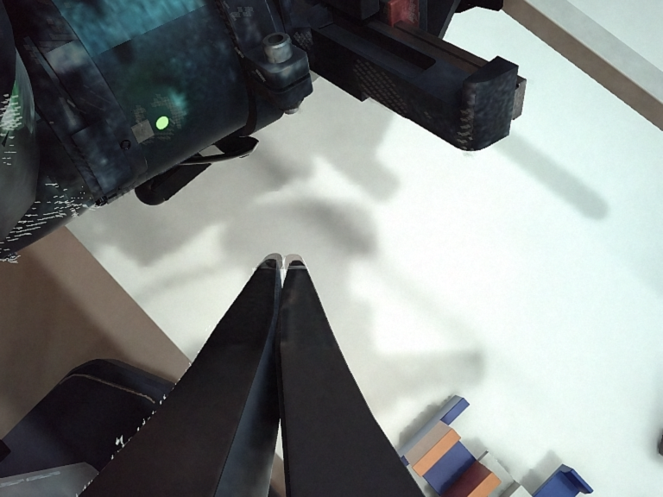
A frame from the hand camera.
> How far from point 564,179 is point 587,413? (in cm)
13.5 cm
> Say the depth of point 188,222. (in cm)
35.0 cm
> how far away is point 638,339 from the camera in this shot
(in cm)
33.4 cm
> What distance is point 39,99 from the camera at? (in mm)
121 mm
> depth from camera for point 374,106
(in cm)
36.1 cm
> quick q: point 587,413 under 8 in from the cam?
no
